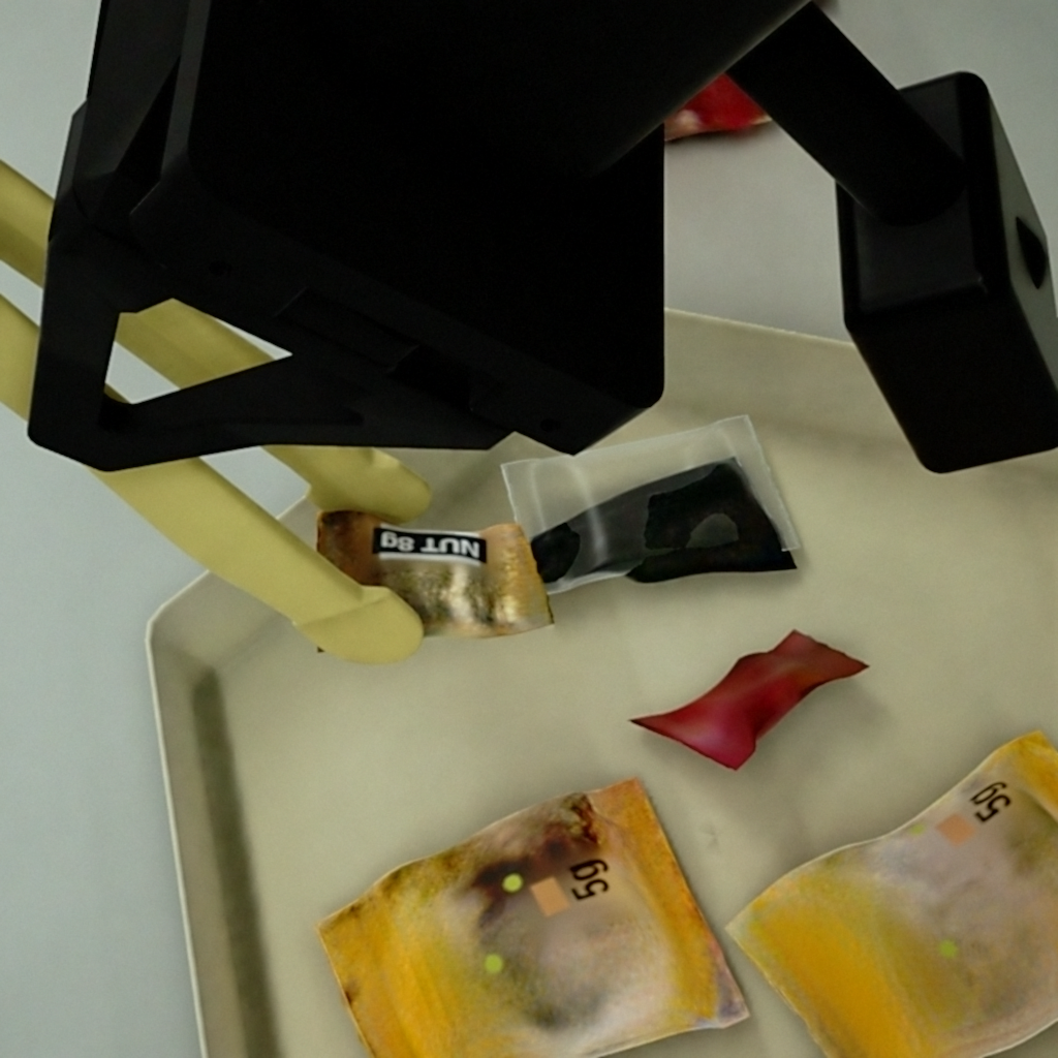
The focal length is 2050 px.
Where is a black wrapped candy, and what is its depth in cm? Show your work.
Pixel: (667, 479)
Edges: (637, 441), (665, 581)
Size in the image = √((665 - 637)² + (581 - 441)²) = 143 px
Real size ≈ 3.1 cm
Depth = focal length × real size / size in the image = 2050 × 3.1 / 143 = 44.4 cm
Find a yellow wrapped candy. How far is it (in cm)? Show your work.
Pixel: (561, 926)
Edges: (357, 1035), (687, 890)
Size in the image = √((687 - 357)² + (1035 - 890)²) = 360 px
Real size ≈ 6.7 cm
Depth = focal length × real size / size in the image = 2050 × 6.7 / 360 = 38.2 cm
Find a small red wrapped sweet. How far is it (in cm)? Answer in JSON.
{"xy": [729, 713], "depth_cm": 39.4}
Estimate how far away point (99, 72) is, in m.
0.246
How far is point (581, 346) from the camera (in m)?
0.238
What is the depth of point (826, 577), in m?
0.425
